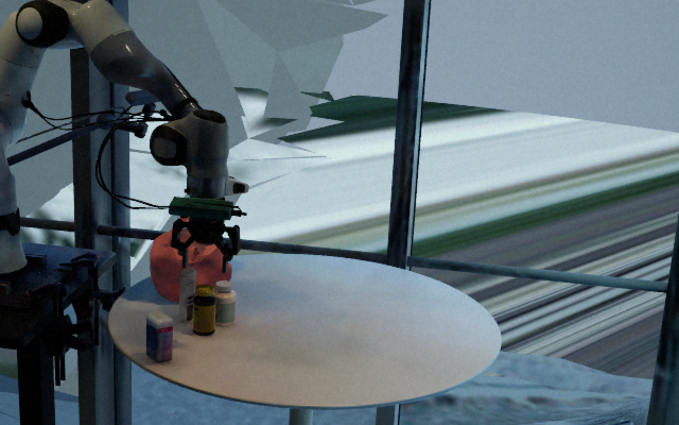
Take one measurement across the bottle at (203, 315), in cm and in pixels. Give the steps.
True size ≈ 8.8 cm
Opposite edges: (203, 335), (204, 296)
Size in pixels = √((204 - 203)² + (335 - 296)²) = 39 px
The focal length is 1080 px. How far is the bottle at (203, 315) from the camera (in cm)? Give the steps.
Distance = focal length × true size / size in pixels = 1080 × 8.8 / 39 = 243.7 cm
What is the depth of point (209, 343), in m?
2.335
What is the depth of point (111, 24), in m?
2.313
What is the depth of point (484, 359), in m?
2.345
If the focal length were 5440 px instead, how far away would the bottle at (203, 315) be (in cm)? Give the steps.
Distance = focal length × true size / size in pixels = 5440 × 8.8 / 39 = 1227.5 cm
